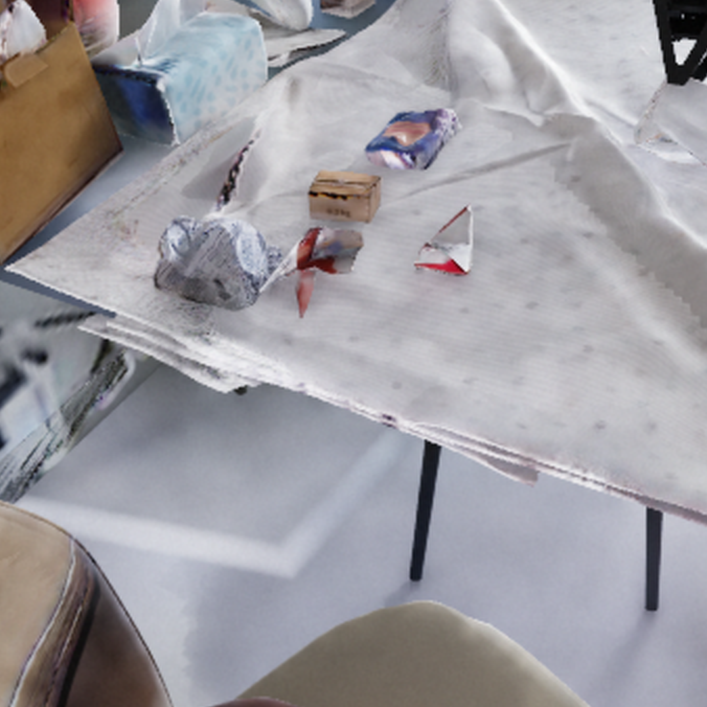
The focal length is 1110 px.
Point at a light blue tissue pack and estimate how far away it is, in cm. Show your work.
Location: (197, 76)
Edge pixels: (142, 25), (222, 117)
Size in the image = √((222 - 142)² + (117 - 25)²) = 122 px
True size ≈ 9.9 cm
Depth = focal length · true size / size in the image = 1110 · 9.9 / 122 = 90.1 cm
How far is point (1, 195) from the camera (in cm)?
79.6
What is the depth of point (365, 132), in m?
0.917
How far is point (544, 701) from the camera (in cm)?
83.6
